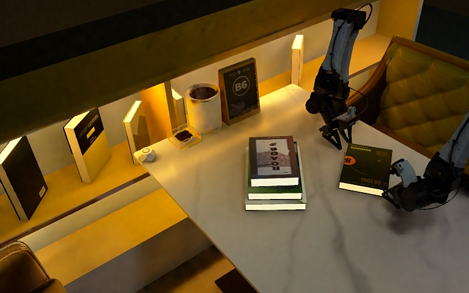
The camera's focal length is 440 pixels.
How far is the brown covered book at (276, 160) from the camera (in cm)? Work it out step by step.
Actual size ~ 15.1 cm
Opposite edges: (249, 162), (296, 160)
Size in pixels = sqrt((296 - 249)**2 + (162 - 160)**2) = 47 px
Depth = focal length * actual size / size in pixels = 440 * 15.1 / 47 = 141.4 cm
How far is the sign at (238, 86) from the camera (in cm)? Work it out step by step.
Actual size ~ 23.7 cm
Opposite edges: (236, 63), (241, 120)
Size in pixels = sqrt((241 - 236)**2 + (120 - 63)**2) = 57 px
Depth = focal length * actual size / size in pixels = 440 * 23.7 / 57 = 182.9 cm
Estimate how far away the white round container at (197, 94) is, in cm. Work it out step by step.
Actual size ~ 19.9 cm
Opposite edges: (201, 83), (207, 133)
Size in pixels = sqrt((207 - 201)**2 + (133 - 83)**2) = 50 px
Depth = focal length * actual size / size in pixels = 440 * 19.9 / 50 = 175.1 cm
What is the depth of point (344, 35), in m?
1.528
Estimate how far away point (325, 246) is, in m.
1.263
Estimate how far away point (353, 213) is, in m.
1.358
